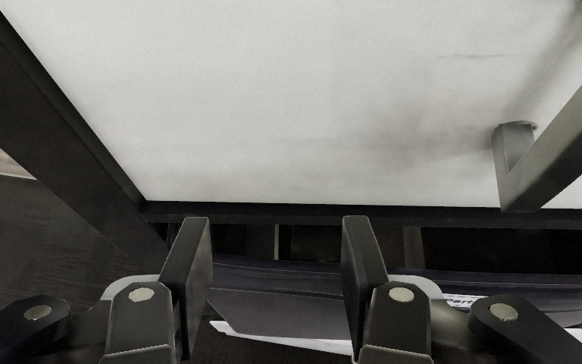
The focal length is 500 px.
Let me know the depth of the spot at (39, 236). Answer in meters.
1.577 meters

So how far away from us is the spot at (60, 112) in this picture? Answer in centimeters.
17.8 centimeters

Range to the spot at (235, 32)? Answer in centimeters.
14.5 centimeters

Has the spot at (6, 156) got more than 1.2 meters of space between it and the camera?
yes

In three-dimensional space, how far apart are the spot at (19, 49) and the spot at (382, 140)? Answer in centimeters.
13.0 centimeters

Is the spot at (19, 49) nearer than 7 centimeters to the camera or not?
no

